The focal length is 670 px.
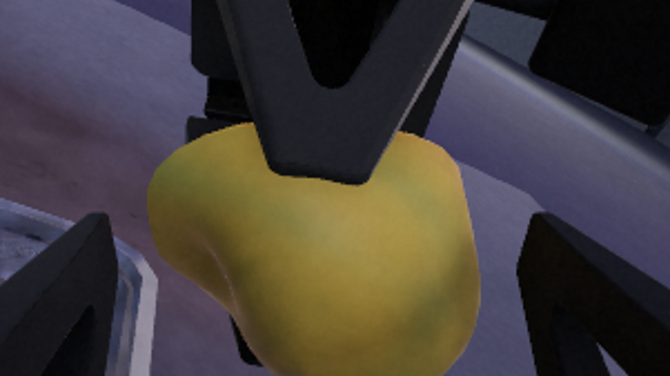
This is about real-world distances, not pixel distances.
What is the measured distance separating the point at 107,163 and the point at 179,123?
1.088 ft

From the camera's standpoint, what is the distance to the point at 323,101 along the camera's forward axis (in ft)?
0.335

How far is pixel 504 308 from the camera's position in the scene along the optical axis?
154.8 centimetres

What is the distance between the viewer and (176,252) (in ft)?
0.416

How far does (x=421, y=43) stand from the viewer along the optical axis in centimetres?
11.1

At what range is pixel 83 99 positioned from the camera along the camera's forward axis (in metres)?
1.291

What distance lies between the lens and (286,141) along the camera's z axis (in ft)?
0.319

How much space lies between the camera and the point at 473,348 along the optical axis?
129.6cm

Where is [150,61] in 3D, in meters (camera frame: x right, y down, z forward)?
(-0.481, -0.330, 1.684)

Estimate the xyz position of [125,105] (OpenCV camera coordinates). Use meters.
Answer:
(-0.443, -0.174, 1.372)

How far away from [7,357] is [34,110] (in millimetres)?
1200

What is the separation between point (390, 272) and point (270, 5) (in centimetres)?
4.8

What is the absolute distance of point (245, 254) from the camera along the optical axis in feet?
0.328

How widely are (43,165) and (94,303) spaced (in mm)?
1013

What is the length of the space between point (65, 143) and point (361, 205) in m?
1.118

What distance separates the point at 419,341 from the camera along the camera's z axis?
112mm

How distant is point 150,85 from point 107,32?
28.3cm

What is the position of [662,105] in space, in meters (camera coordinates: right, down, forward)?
(0.091, -0.023, 0.192)
